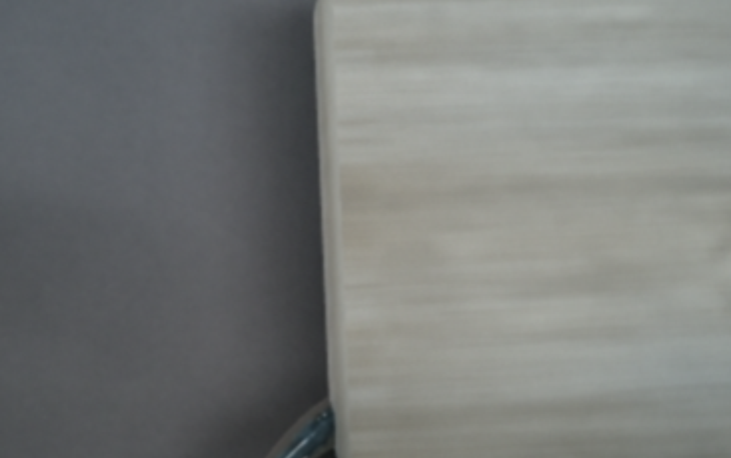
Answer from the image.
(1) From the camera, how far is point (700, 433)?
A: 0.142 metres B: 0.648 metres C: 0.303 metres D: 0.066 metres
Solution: A
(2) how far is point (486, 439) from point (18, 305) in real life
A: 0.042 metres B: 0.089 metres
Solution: B
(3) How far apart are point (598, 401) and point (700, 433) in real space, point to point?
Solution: 0.018 metres.
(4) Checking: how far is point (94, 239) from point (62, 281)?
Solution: 0.010 metres.
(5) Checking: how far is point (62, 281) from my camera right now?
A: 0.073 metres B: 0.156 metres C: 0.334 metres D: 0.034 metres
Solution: B
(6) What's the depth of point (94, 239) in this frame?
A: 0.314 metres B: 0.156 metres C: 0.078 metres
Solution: B
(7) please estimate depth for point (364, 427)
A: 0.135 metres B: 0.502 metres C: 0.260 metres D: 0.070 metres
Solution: A
